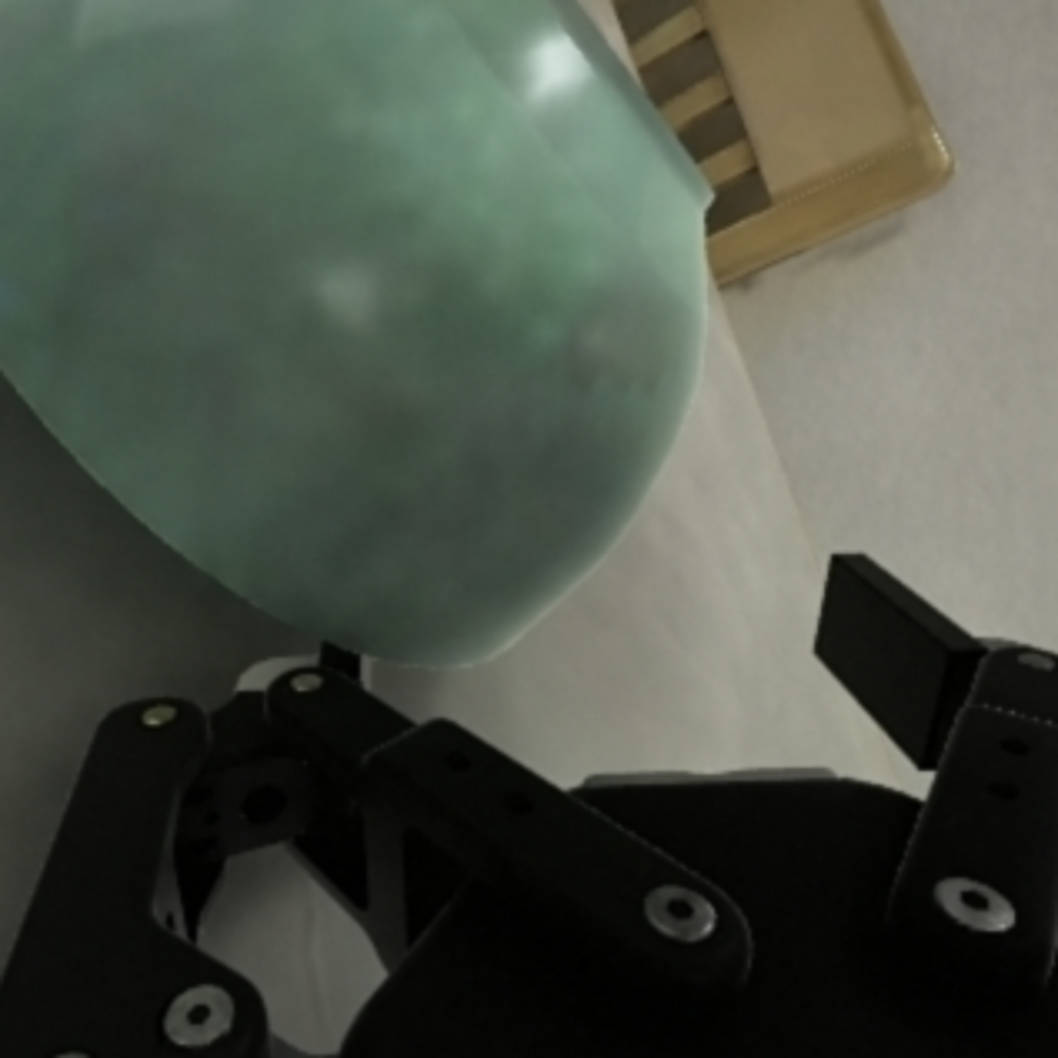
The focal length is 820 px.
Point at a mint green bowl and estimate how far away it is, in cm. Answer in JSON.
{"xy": [415, 205], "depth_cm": 9.2}
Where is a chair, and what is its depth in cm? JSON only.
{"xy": [826, 68], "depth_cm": 56.2}
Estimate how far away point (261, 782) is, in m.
0.108
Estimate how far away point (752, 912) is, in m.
0.077
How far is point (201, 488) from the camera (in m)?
0.100
